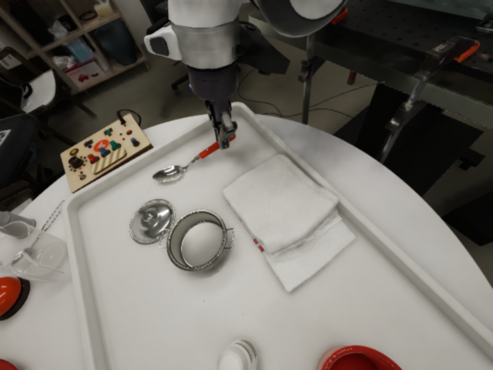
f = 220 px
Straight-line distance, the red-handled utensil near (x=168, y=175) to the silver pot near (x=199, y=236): 0.161 m.
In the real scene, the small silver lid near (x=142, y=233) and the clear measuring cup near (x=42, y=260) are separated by 0.168 m, point to point.
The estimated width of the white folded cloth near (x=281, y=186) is 0.148 m.
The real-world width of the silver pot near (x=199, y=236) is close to 0.097 m.
